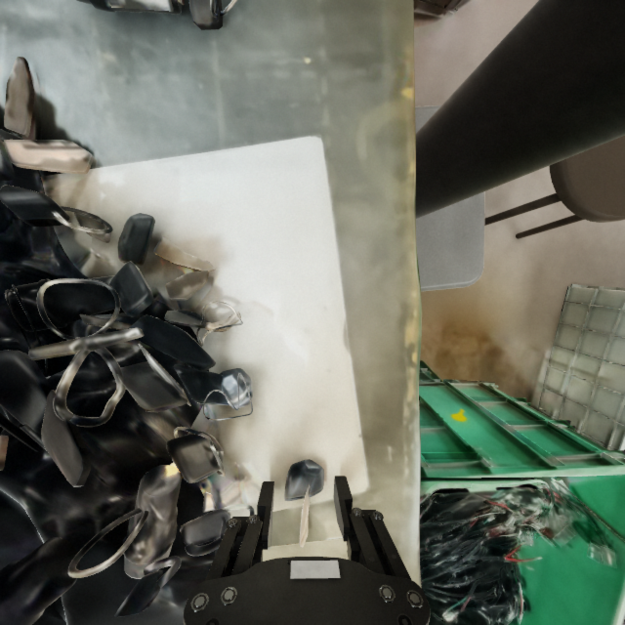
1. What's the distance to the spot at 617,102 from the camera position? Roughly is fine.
19 cm.
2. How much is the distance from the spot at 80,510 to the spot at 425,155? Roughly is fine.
47 cm.
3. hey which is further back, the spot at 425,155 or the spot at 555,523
The spot at 555,523.
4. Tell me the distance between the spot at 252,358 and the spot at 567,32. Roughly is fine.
29 cm.
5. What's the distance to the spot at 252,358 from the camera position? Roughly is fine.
17 cm.
